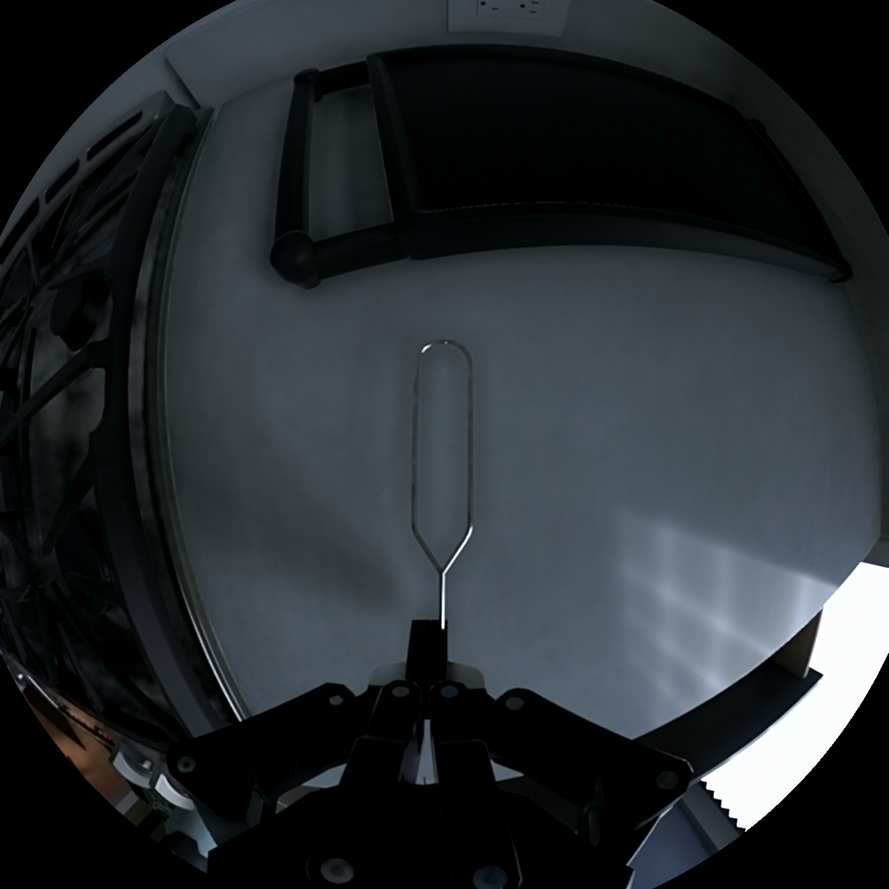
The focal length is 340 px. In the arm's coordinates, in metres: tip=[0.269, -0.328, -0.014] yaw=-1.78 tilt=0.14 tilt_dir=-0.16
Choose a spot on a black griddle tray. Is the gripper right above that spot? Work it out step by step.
Black griddle tray: at (621, 179)
Going straight down, the gripper lands at: (432, 614)
Error right in the image: about 0.103 m
Error up in the image: about 0.227 m
Image right, in the arm's axes = (cos(yaw), sin(yaw)) = (cos(-1.78), sin(-1.78)) = (-0.208, -0.978)
Image up, in the arm's axes = (-sin(yaw), cos(yaw)) = (0.978, -0.208)
Move = error right * image right + error up * image up = 0.103 * (-0.208, -0.978) + 0.227 * (0.978, -0.208) = (0.201, -0.148) m
Target = tip + move = (0.269, -0.328) + (0.201, -0.148) = (0.470, -0.476) m
Distance to move = sqrt(0.201^2 + (-0.148)^2) = 0.250 m
Lined up (within 0.02 m)? 0.250 >= 0.02, so no
